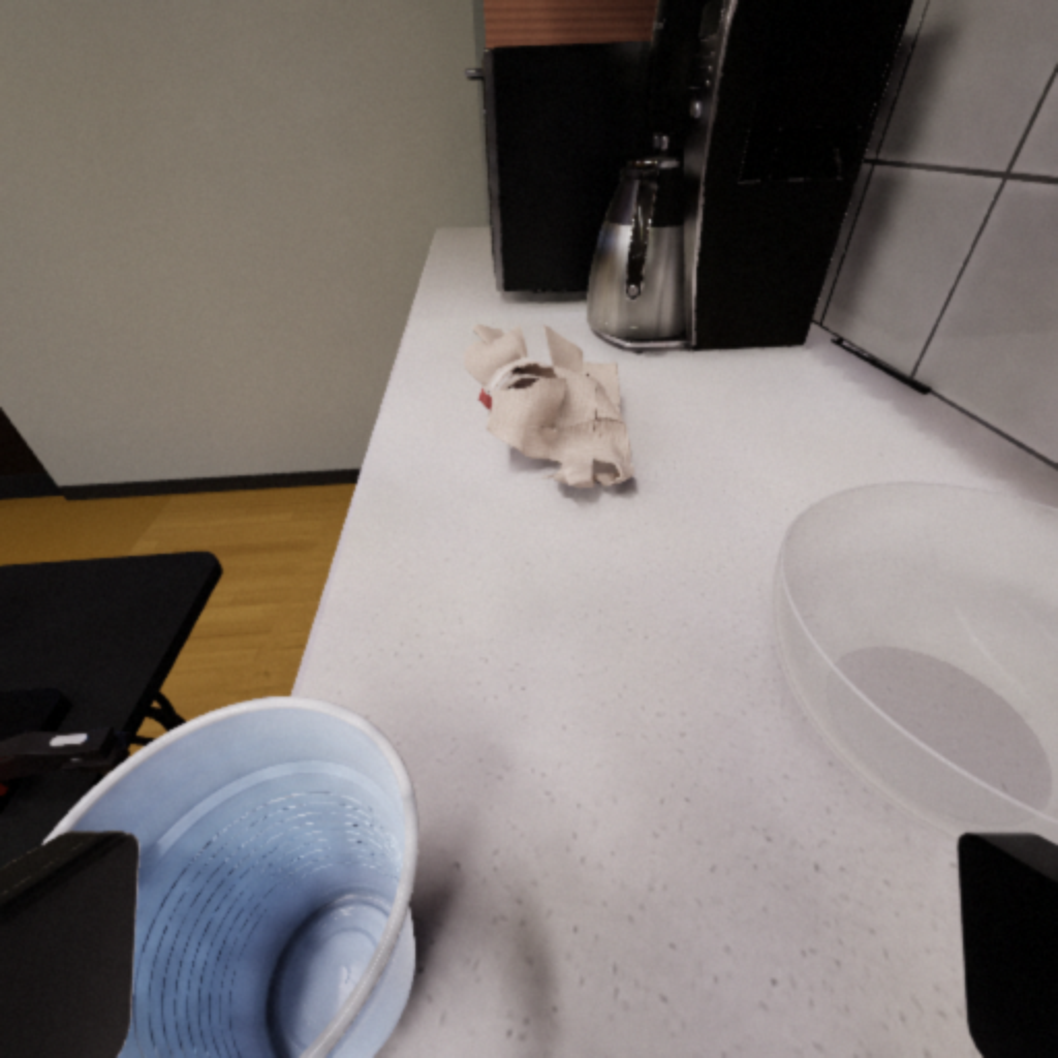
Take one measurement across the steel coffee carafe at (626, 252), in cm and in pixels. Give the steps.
Physical size ≈ 11.5 cm
Edges: (595, 252), (683, 252)
Size in the image = 683 - 595 = 88 px
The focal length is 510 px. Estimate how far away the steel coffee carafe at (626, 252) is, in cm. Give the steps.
Distance from the camera = focal length · physical size / size in the image = 510 · 11.5 / 88 = 66.6 cm
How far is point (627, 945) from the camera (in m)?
0.202
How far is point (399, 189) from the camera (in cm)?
143.2
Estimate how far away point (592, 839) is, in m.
0.231
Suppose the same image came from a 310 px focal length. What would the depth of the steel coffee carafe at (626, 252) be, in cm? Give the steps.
Distance from the camera = focal length · physical size / size in the image = 310 · 11.5 / 88 = 40.5 cm
